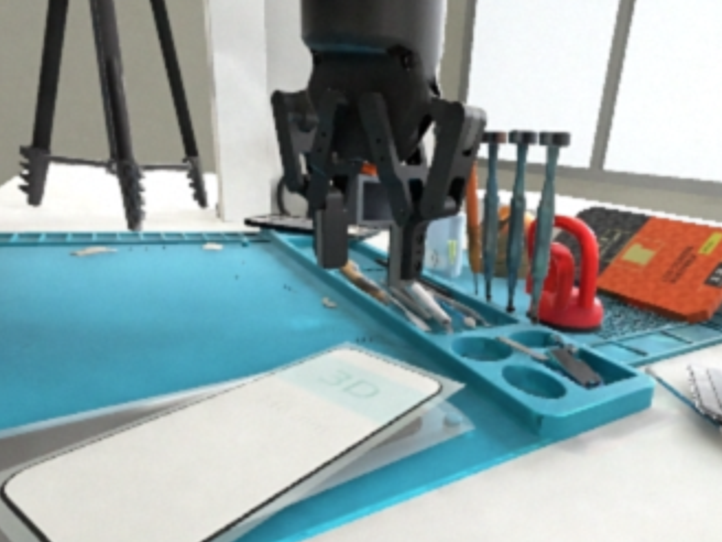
deeper of the orange black box near (681, 291) and the surface at (714, 448): the orange black box near (681, 291)
depth of the surface at (419, 377): 22.0 centimeters
lens-to-white screen protector card near (111, 536) distance: 13.3 centimeters
the orange black box near (681, 291)–the white screen protector card near (111, 536) distance: 40.1 centimeters
point-to-point distance the surface at (117, 521)–the surface at (219, 523): 2.6 centimeters
the surface at (454, 150)-the surface at (117, 521) closer to camera: the surface at (117, 521)
